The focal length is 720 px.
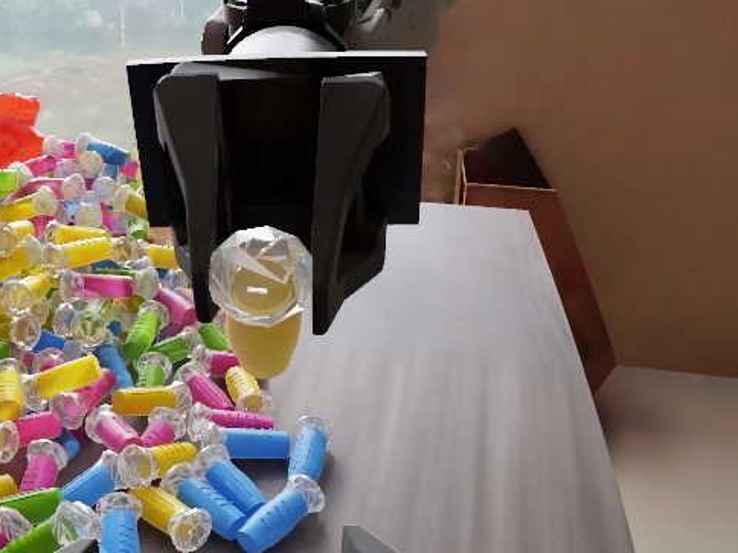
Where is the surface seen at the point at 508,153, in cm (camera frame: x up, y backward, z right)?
(31.8, -184.6, 36.8)

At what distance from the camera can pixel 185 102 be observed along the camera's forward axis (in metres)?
0.199

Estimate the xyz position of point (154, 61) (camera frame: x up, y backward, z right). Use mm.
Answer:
(73, -230, -72)

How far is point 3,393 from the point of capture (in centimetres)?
40.7

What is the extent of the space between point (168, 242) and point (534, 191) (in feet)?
3.816

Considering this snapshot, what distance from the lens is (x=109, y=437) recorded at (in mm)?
407

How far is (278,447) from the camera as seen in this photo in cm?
43.9

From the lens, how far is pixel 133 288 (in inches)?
20.48

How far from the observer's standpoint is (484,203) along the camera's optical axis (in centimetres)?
168.3

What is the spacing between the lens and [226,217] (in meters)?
0.223

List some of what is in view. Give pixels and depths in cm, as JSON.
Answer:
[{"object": "blue cylinder", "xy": [304, 494], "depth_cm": 39.0}]

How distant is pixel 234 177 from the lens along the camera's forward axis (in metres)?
0.254

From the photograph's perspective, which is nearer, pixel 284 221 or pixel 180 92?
pixel 180 92

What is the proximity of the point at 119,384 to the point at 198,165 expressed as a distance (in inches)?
13.27

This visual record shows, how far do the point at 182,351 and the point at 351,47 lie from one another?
29.5 centimetres

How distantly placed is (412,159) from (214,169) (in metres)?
0.090
